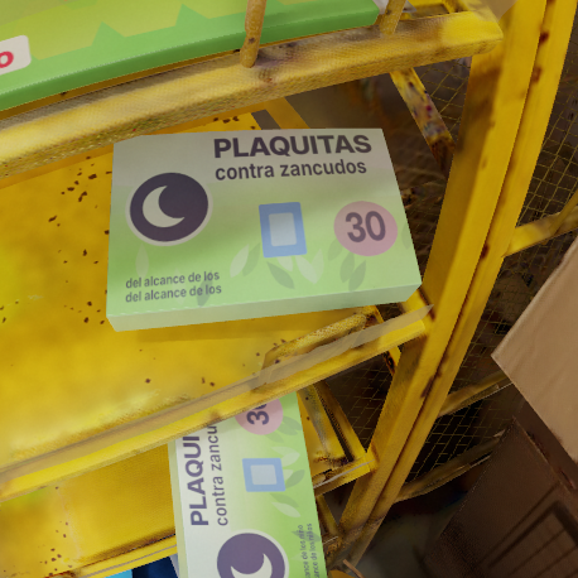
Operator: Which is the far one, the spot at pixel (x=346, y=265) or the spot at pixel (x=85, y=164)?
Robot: the spot at pixel (x=85, y=164)
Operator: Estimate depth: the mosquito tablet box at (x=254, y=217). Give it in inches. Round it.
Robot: about 10in
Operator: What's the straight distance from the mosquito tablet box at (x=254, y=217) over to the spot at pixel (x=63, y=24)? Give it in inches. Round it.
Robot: about 5in
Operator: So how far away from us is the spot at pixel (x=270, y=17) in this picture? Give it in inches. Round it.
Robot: about 5in
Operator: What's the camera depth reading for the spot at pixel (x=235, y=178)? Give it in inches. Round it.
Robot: about 10in
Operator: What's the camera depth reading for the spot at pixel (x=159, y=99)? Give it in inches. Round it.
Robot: about 5in
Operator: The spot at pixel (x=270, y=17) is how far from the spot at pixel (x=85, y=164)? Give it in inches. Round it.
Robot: about 8in
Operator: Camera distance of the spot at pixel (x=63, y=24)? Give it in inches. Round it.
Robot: about 5in
